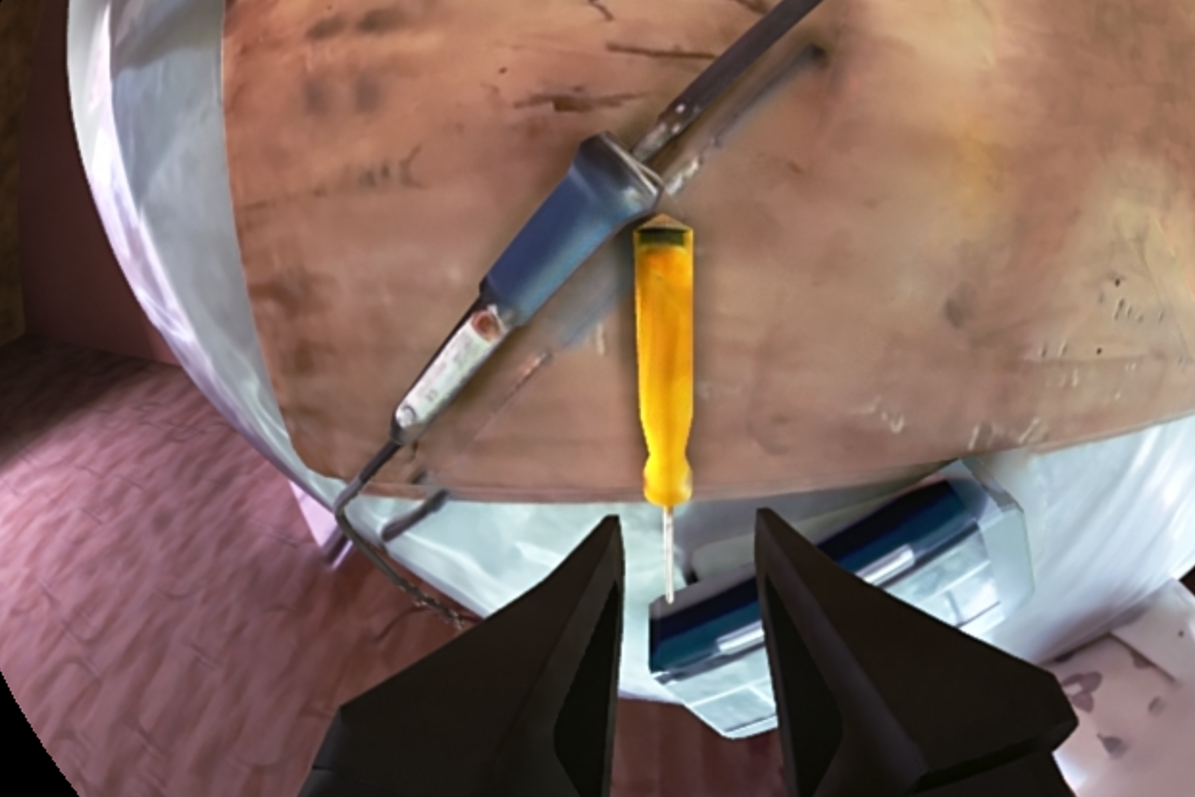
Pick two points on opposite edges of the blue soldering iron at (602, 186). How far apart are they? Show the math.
Physical size ~ 2.5 cm
Edges: (572, 161), (640, 217)
Size in the image = sqrt((640 - 572)**2 + (217 - 161)**2) = 88 px
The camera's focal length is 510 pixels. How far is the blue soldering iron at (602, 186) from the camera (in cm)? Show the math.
Distance = focal length * physical size / size in the image = 510 * 2.5 / 88 = 14.5 cm
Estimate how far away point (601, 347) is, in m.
0.178
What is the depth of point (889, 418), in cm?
19.0
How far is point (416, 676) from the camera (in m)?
0.043
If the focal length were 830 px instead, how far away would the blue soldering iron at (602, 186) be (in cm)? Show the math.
Distance = focal length * physical size / size in the image = 830 * 2.5 / 88 = 23.6 cm
